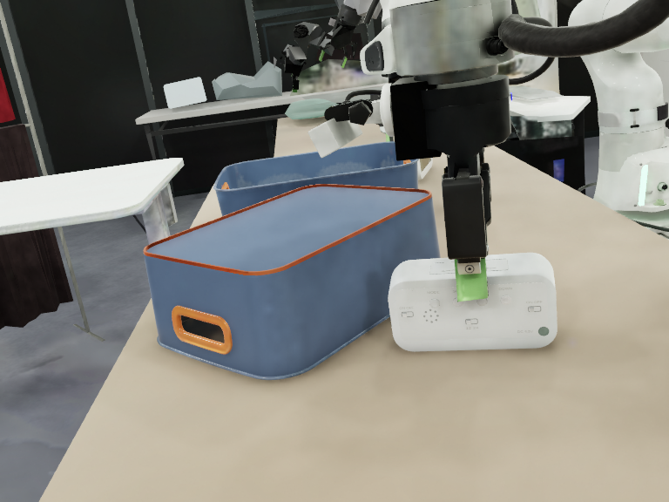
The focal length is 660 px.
The actual distance between the white digital clock at <415, 325> and the blue basket at <267, 282> is close to 13.0 centimeters.
For point <658, 313> versus point <106, 444>, closer to the camera is point <106, 444>.
From the viewpoint of this photo, the blue basket at <267, 282> is 52.6 centimeters away.
Of point <131, 204> and the white digital clock at <415, 325>, the one nearer the lens is the white digital clock at <415, 325>.
Point <597, 355> is at a depth of 51.9 centimeters.
From point <106, 444> to point <597, 355> it is 38.2 centimeters.
